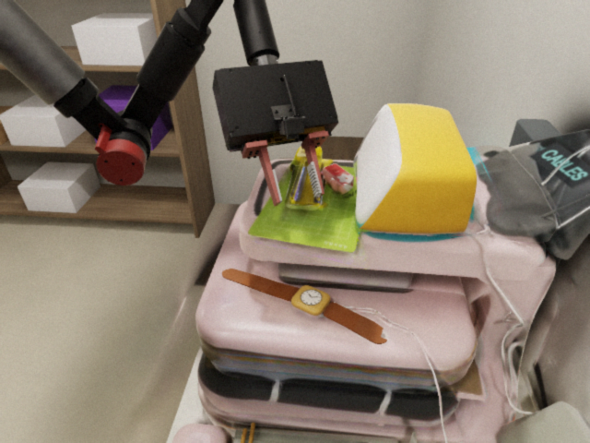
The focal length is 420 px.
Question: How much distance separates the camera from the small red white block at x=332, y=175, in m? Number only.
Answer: 0.618

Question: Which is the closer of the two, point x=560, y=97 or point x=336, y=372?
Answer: point x=336, y=372

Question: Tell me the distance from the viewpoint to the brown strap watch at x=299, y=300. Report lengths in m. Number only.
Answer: 0.576

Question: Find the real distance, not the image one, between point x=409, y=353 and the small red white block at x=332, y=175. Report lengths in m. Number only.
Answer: 0.264

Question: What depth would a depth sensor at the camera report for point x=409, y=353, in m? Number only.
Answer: 0.537

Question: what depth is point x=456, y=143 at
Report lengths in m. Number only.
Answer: 0.521

